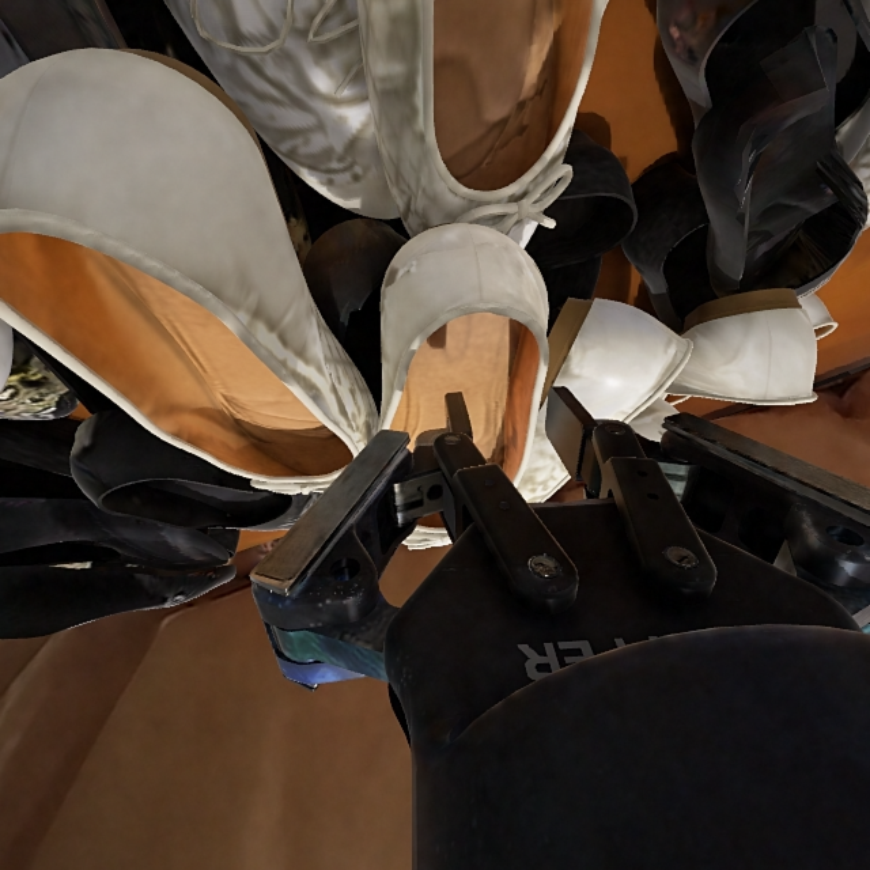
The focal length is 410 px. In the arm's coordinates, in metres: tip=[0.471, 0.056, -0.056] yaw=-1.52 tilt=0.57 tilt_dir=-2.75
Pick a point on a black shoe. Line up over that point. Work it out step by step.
Black shoe: pixel (780, 117)
Going straight down, the gripper lands at: (475, 347)
Error right in the image ~ 0.132 m
Error up in the image ~ 0.063 m
Image right, in the arm's axes = (cos(yaw), sin(yaw)) = (cos(-1.52), sin(-1.52)) = (0.051, -0.999)
Image up, in the arm's axes = (-sin(yaw), cos(yaw)) = (0.999, 0.051)
Move = error right * image right + error up * image up = 0.132 * (0.051, -0.999) + 0.063 * (0.999, 0.051) = (0.070, -0.129) m
Goal = tip + move = (0.471, 0.056) + (0.070, -0.129) = (0.541, -0.073) m
Length of the move = sqrt(0.070**2 + (-0.129)**2) = 0.147 m
Already lined up (within 0.02 m)? 0.147 >= 0.02, so no
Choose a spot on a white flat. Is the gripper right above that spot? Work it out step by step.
White flat: pixel (759, 363)
Going straight down, the gripper lands at: (475, 347)
Error right in the image ~ 0.176 m
Error up in the image ~ -0.051 m
Image right, in the arm's axes = (cos(yaw), sin(yaw)) = (cos(-1.52), sin(-1.52)) = (0.051, -0.999)
Image up, in the arm's axes = (-sin(yaw), cos(yaw)) = (0.999, 0.051)
Move = error right * image right + error up * image up = 0.176 * (0.051, -0.999) + (-0.051) * (0.999, 0.051) = (-0.042, -0.178) m
Goal = tip + move = (0.471, 0.056) + (-0.042, -0.178) = (0.429, -0.122) m
Length of the move = sqrt((-0.042)**2 + (-0.178)**2) = 0.183 m
Lined up (within 0.02 m)? 0.183 >= 0.02, so no
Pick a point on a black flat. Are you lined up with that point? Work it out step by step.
Black flat: pixel (57, 597)
Going straight down, the gripper lands at: (475, 347)
Error right in the image ~ -0.289 m
Error up in the image ~ -0.152 m
Image right, in the arm's axes = (cos(yaw), sin(yaw)) = (cos(-1.52), sin(-1.52)) = (0.051, -0.999)
Image up, in the arm's axes = (-sin(yaw), cos(yaw)) = (0.999, 0.051)
Move = error right * image right + error up * image up = -0.289 * (0.051, -0.999) + (-0.152) * (0.999, 0.051) = (-0.167, 0.281) m
Goal = tip + move = (0.471, 0.056) + (-0.167, 0.281) = (0.304, 0.337) m
Length of the move = sqrt((-0.167)**2 + 0.281**2) = 0.327 m
Lined up (within 0.02 m)? 0.327 >= 0.02, so no
